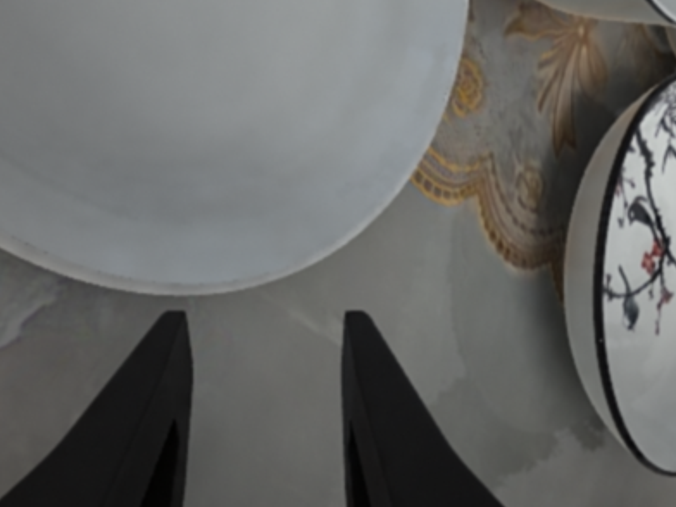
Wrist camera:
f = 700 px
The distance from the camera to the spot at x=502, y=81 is 11.0 in.
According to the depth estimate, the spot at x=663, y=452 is 13.1 in from the camera.
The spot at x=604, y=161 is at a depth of 11.1 in.
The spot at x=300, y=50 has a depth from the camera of 7.8 in.
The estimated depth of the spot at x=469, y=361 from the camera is 10.9 in.
